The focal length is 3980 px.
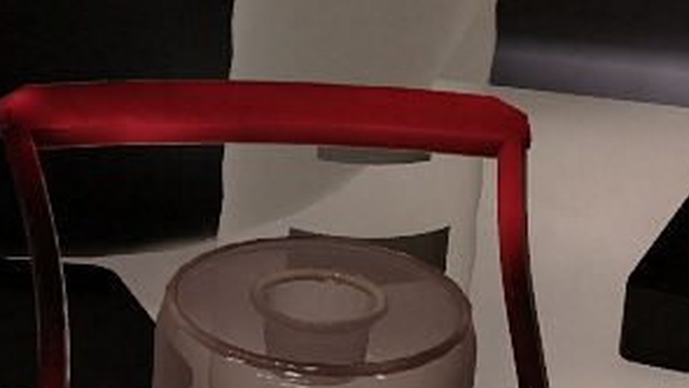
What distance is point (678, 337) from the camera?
0.991 meters

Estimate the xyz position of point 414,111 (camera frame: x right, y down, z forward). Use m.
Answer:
(0.014, -0.017, 0.803)

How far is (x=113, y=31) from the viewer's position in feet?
3.083

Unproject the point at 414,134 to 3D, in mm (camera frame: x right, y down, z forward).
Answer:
(14, -12, 800)

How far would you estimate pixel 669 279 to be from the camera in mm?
995

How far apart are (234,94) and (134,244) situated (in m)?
0.184

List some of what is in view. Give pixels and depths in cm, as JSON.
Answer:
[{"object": "water jug", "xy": [262, 351], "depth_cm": 70.1}]

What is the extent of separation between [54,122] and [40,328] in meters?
0.051

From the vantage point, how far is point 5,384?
951 millimetres

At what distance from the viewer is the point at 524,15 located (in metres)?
1.153

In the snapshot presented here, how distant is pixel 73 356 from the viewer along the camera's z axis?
0.963 metres

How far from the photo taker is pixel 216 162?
96.6cm

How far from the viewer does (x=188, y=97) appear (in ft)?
2.624

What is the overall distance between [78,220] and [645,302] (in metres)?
0.143
